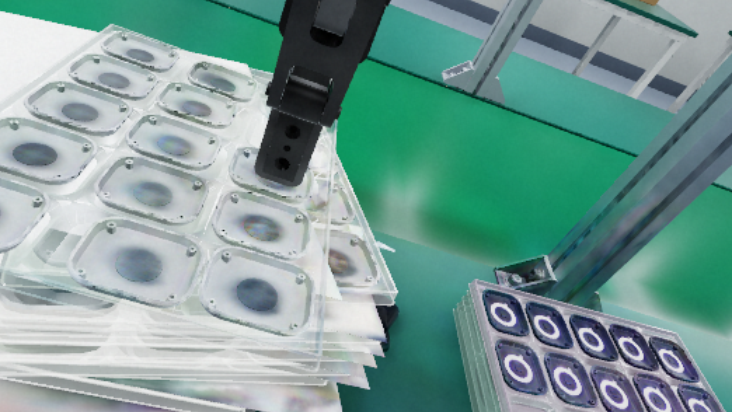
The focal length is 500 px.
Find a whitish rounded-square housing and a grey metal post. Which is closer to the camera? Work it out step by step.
Whitish rounded-square housing: at (133, 276), depth ≈ 17.1 cm
Grey metal post: at (679, 168), depth ≈ 39.9 cm
Comparison: 17.1 < 39.9
Closer: whitish rounded-square housing
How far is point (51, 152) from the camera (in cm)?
20.6
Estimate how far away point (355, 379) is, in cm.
23.5
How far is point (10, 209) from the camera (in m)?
0.176
